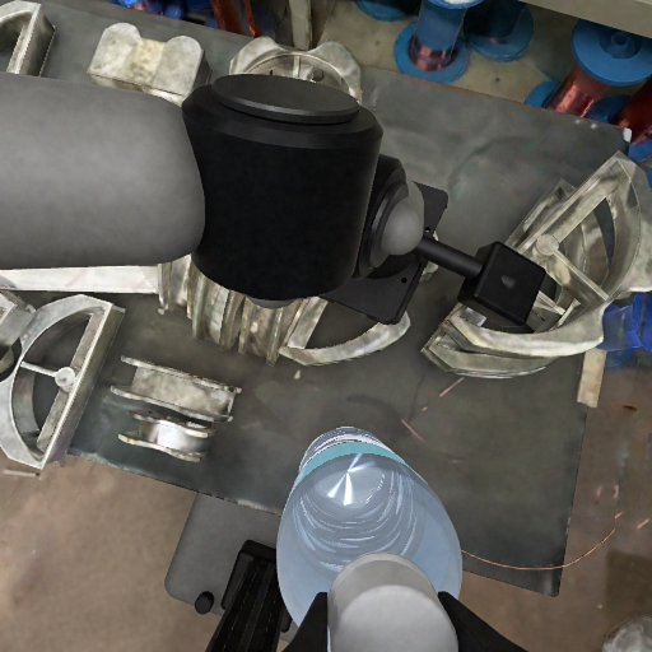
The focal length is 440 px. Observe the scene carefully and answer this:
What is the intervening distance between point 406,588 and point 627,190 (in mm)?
348

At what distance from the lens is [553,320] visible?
35.8 centimetres

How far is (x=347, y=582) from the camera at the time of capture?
13.0cm

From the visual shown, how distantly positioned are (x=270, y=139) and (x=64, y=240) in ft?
0.214

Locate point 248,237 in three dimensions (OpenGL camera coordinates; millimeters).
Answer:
(-24, 27, -135)

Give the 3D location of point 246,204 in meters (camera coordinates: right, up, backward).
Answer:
(-0.023, 0.035, -0.128)

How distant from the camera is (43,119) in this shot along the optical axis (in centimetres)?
11.5

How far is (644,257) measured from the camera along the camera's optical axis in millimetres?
323

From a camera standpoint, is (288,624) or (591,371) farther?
(288,624)

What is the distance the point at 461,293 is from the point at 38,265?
0.750 feet

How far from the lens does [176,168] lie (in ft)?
0.413

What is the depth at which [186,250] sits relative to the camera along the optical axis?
0.145 metres

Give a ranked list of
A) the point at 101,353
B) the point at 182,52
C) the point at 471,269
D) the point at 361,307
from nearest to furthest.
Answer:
the point at 471,269
the point at 361,307
the point at 101,353
the point at 182,52

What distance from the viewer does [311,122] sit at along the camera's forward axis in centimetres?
12.3

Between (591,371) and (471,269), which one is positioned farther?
(591,371)

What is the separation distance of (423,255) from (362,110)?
143 mm

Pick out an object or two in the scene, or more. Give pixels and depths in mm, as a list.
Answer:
- beige block [588,381]: 393 mm
- curved grey metal bracket [618,177]: 341 mm

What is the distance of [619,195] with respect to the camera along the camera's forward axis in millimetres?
345
